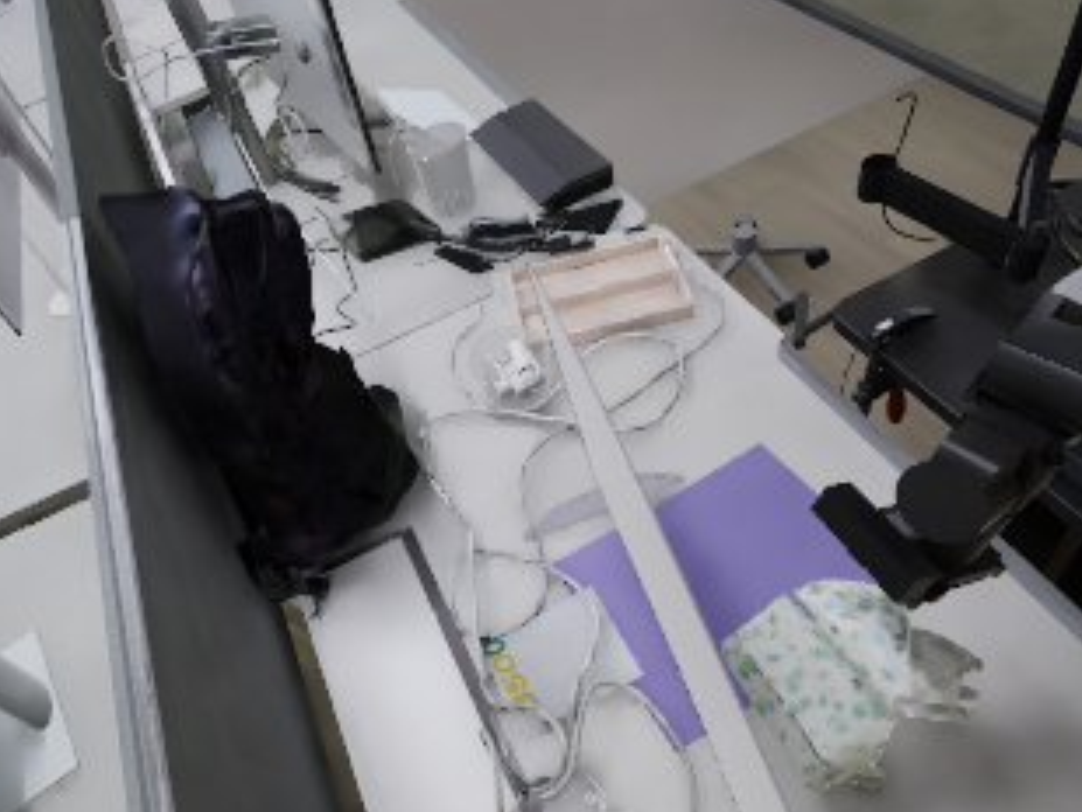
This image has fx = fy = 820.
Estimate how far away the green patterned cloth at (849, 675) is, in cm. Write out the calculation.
Real size ~ 15.7 cm
Edges: (771, 731), (917, 628)
Apparent size = sqrt((917 - 771)**2 + (731 - 628)**2) = 179 px
Distance = focal length * real size / apparent size = 820 * 15.7 / 179 = 71.9 cm
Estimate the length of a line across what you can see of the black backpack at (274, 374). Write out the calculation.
Real size ~ 45.4 cm
Edges: (197, 196), (348, 545)
Apparent size = sqrt((348 - 197)**2 + (545 - 196)**2) = 380 px
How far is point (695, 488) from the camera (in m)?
1.034
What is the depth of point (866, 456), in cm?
100.6
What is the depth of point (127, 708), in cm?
56.4
